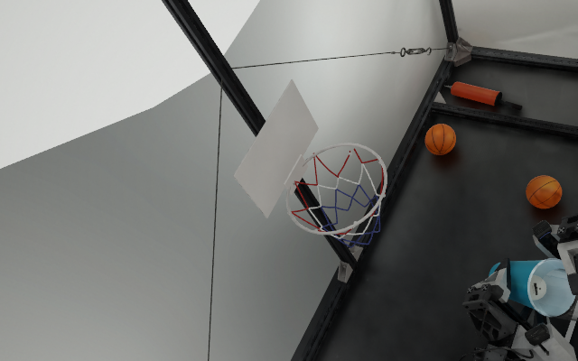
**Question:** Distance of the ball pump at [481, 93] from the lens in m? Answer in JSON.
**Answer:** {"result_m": 1.39}

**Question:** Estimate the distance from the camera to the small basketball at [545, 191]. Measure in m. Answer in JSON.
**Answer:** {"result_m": 1.18}

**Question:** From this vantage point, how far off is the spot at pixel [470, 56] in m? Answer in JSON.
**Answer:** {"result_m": 1.48}

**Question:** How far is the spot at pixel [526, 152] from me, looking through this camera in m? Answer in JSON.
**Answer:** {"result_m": 1.31}

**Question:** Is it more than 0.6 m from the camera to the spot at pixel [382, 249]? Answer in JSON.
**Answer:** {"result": true}

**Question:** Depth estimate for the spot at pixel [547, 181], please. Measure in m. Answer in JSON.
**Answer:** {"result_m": 1.19}

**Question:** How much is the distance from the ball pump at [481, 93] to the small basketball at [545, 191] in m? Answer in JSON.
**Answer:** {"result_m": 0.31}

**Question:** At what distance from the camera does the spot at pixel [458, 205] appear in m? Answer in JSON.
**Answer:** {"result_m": 1.30}

